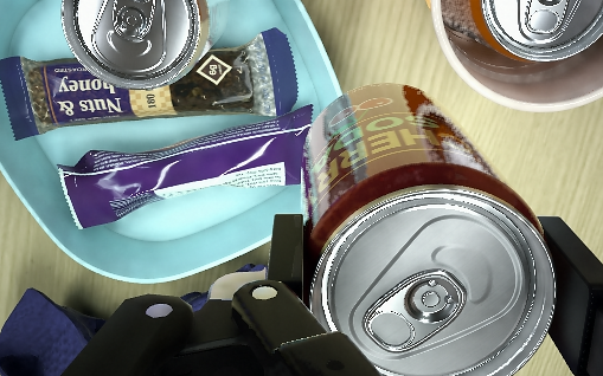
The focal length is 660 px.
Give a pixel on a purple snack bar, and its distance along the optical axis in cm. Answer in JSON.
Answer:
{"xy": [168, 168], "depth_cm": 35.4}

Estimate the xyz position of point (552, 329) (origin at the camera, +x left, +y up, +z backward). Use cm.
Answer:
(-5.6, -3.2, -14.9)

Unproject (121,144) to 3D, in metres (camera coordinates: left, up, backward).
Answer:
(0.103, 0.025, -0.380)

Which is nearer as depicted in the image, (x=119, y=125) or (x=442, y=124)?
(x=442, y=124)

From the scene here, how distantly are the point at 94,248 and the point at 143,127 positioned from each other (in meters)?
0.08

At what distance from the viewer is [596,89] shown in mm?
257

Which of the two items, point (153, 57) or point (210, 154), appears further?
point (210, 154)

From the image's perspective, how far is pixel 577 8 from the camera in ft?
0.83

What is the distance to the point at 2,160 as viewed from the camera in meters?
0.36

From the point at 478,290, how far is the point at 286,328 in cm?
5.4

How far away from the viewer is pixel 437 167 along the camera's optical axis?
142mm

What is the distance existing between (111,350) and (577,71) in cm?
23.8

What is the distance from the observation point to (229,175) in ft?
1.17

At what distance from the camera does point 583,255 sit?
142 mm

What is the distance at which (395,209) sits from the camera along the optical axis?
0.460 ft

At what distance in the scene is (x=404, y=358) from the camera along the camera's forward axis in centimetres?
15.2

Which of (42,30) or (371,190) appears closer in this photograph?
(371,190)

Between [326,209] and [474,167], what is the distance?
34 millimetres
